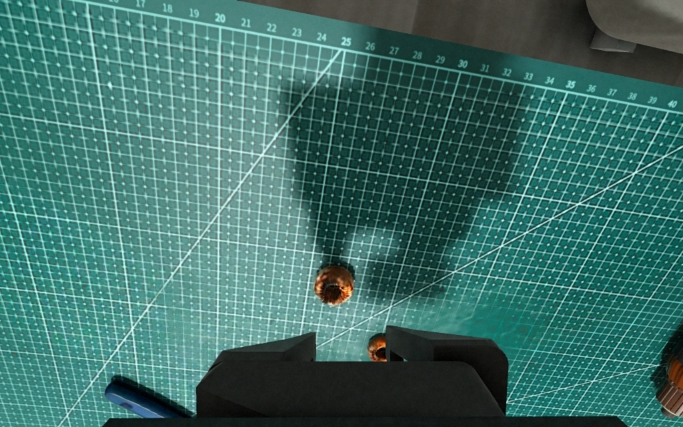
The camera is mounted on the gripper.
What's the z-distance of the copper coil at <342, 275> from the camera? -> 18.6cm.
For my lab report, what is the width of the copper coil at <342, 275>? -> 2.1cm.
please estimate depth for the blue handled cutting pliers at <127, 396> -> 22.3cm.
